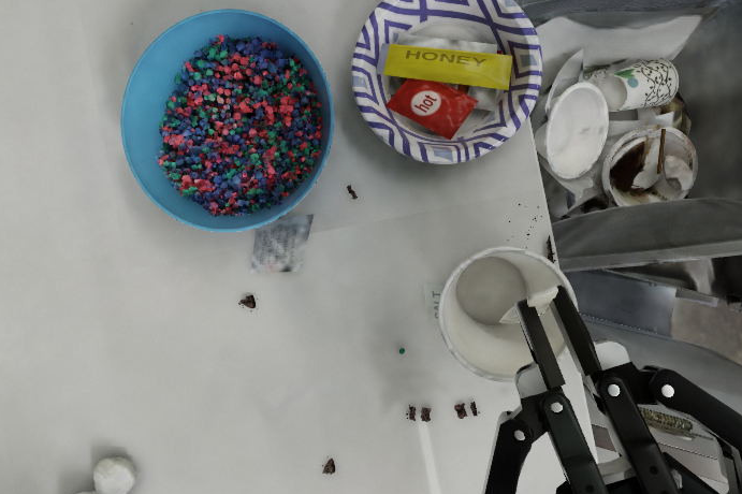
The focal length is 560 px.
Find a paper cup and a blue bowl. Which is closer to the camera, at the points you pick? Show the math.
Paper cup: pixel (651, 87), depth ~ 90.6 cm
Blue bowl: pixel (237, 24), depth ~ 44.9 cm
Comparison: 44.9 < 90.6
Answer: blue bowl
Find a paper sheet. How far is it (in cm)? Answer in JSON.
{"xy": [576, 30], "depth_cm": 84.1}
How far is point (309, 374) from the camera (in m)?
0.497
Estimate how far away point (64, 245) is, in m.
0.530
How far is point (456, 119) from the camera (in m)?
0.458
